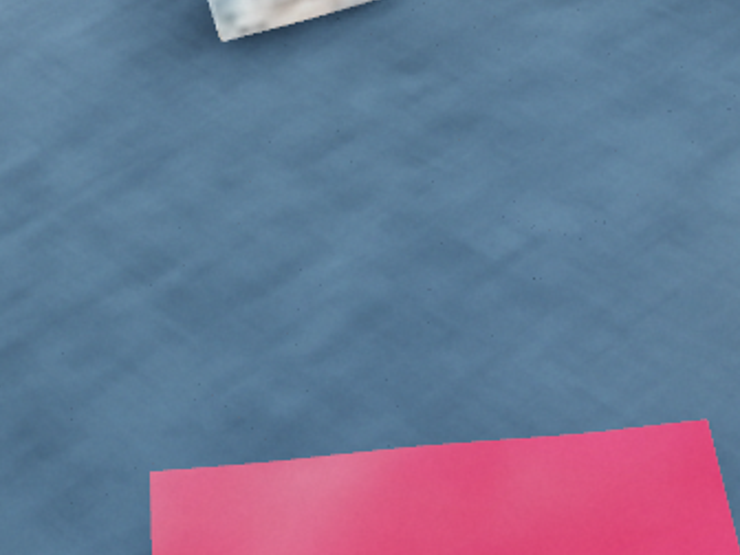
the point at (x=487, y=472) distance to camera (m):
0.33
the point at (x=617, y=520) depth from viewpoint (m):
0.32
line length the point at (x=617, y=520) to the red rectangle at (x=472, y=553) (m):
0.02
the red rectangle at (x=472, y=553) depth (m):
0.32
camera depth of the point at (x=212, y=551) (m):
0.33
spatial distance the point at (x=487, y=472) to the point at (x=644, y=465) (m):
0.02
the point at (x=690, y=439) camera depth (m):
0.33
